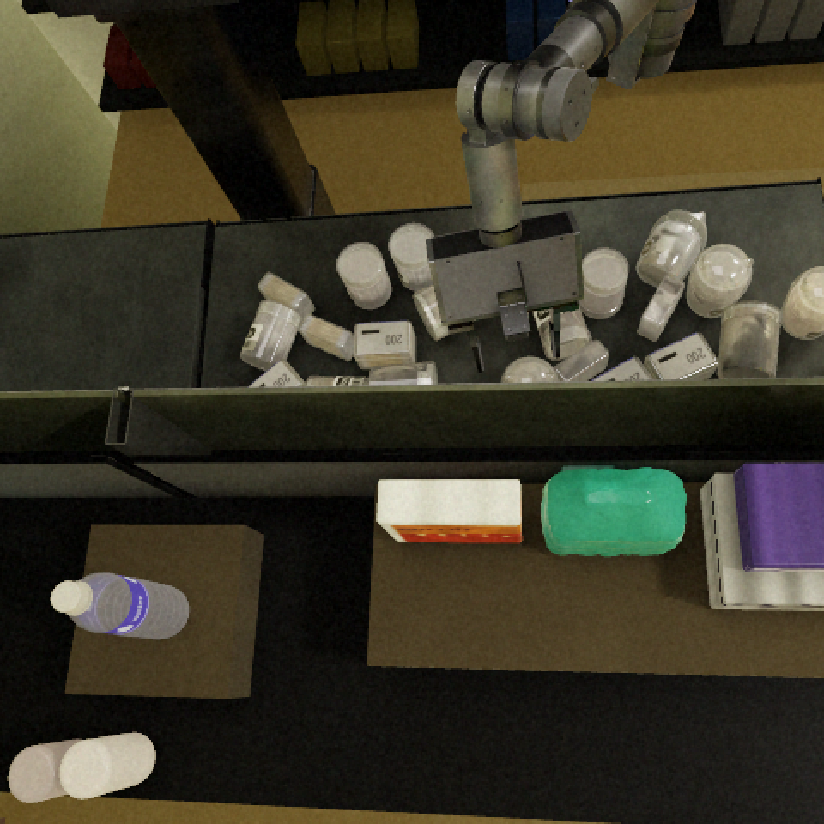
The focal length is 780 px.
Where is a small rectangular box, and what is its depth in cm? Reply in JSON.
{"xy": [282, 292], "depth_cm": 108.2}
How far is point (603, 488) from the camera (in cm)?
73.5
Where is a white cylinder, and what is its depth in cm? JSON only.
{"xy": [96, 773], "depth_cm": 84.8}
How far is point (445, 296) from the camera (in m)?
0.80
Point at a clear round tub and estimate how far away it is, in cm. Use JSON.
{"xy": [268, 342], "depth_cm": 105.2}
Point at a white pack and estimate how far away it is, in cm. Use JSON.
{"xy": [807, 591], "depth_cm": 74.7}
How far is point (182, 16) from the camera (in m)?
1.11
